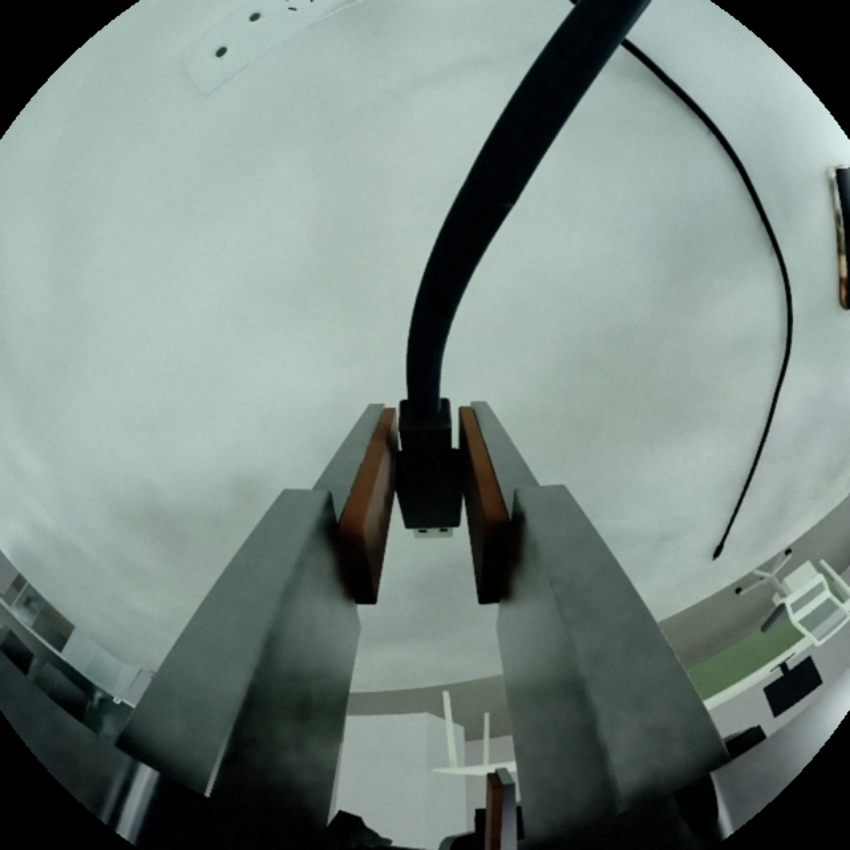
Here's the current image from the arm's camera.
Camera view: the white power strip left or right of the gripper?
left
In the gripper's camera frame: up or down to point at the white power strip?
up
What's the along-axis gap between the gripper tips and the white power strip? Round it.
4 in
